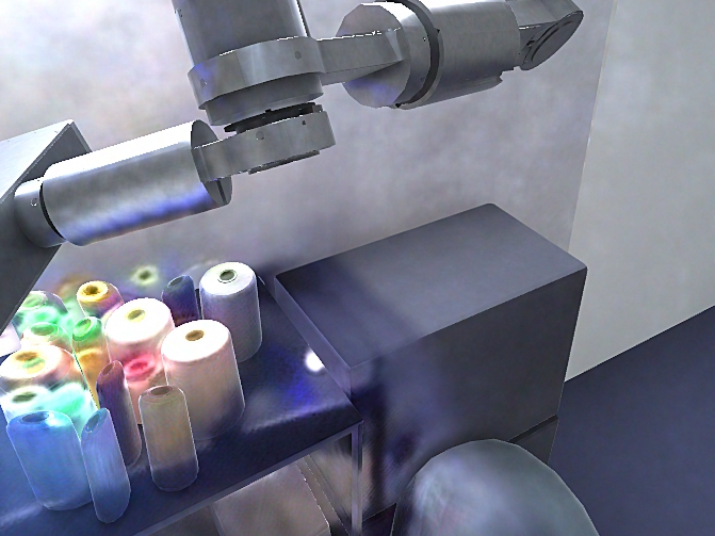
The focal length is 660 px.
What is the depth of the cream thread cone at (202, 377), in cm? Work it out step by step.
Physical span ≈ 10.9 cm
Edges: (191, 322), (215, 436)
Apparent span = sqrt((215 - 191)^2 + (436 - 322)^2) = 116 px
Depth = focal length * physical span / apparent span = 660 * 10.9 / 116 = 62.0 cm
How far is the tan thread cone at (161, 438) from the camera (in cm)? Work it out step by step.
Physical span ≈ 3.7 cm
Edges: (146, 442), (191, 433)
Apparent span = sqrt((191 - 146)^2 + (442 - 433)^2) = 46 px
Depth = focal length * physical span / apparent span = 660 * 3.7 / 46 = 53.1 cm
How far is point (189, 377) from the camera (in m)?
0.58
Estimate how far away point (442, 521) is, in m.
0.81
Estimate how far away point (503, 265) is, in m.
0.88
